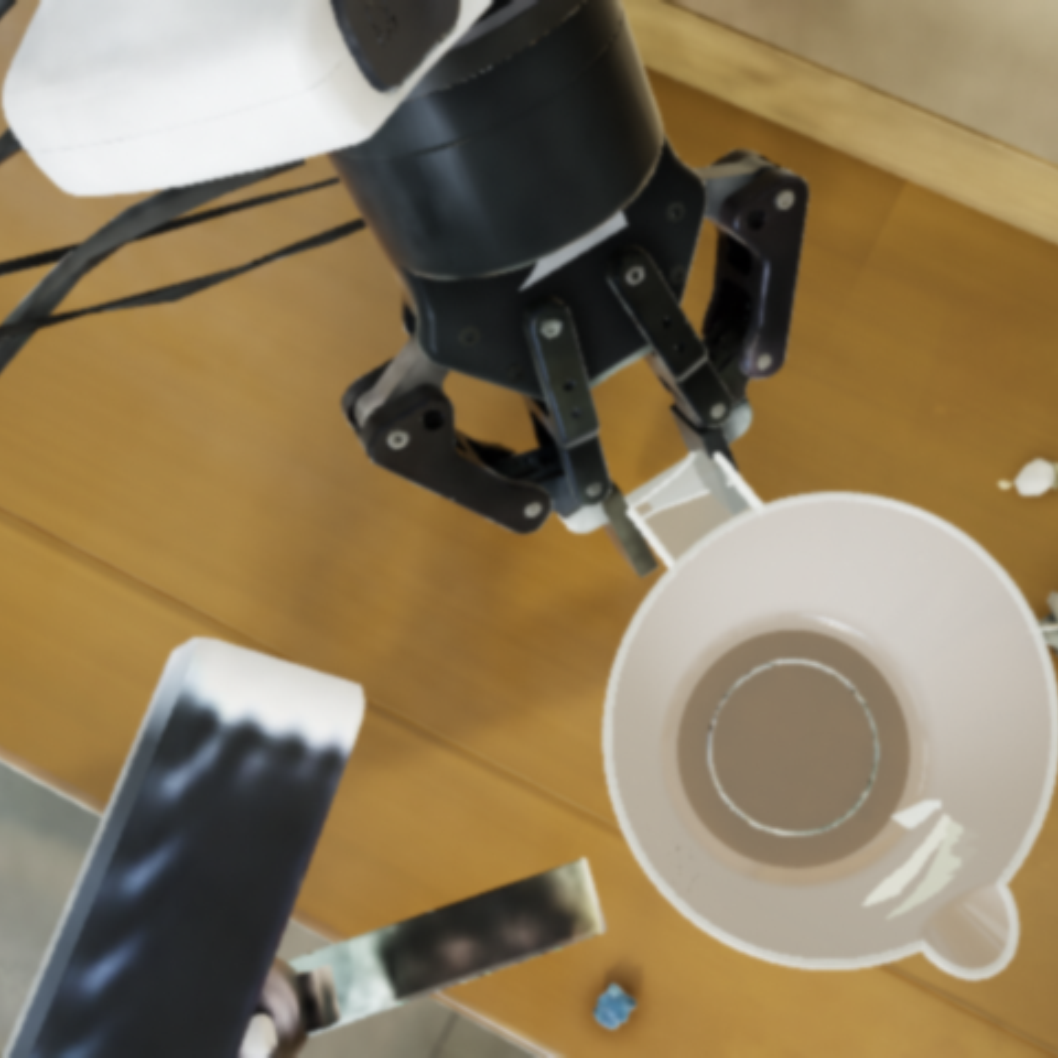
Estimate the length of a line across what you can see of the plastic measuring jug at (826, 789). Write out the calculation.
Physical span ≈ 13.7 cm
Edges: (809, 969), (854, 494)
Span in the image = √((854 − 809)² + (969 − 494)²) = 477 px
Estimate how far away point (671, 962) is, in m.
0.405
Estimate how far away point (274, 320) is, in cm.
47.1
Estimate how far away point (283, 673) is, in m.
0.194
